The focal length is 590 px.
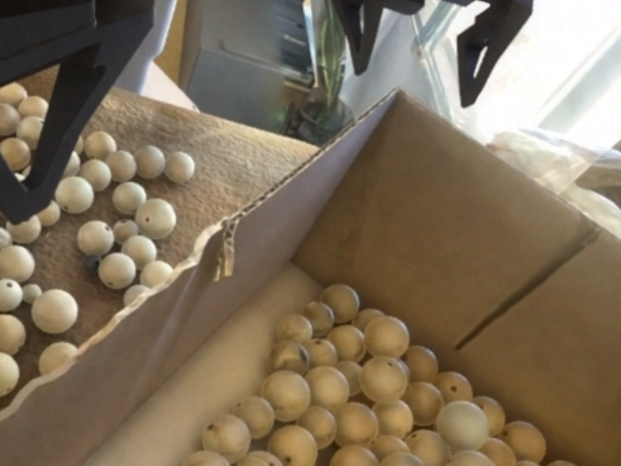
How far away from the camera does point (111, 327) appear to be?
0.575 feet

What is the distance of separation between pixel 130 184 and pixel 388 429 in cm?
24.7

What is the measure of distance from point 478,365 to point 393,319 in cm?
7.5

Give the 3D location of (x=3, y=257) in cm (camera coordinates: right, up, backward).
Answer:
(-19.0, -1.5, -34.1)

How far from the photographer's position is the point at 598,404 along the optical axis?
15.85 inches

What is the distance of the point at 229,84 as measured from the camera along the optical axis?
1.654m

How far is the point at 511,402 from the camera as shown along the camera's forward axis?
0.433 metres

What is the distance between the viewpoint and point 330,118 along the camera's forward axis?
1.862m

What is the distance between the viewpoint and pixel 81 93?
15.7 centimetres

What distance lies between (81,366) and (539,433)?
346 mm

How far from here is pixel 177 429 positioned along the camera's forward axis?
0.335 metres

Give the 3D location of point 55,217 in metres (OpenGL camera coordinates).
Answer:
(-0.178, 0.011, -0.389)

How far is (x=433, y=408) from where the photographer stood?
15.65 inches

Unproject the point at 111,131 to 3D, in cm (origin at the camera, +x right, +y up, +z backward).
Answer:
(-17.2, 8.7, -49.0)

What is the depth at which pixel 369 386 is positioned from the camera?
37.8 cm
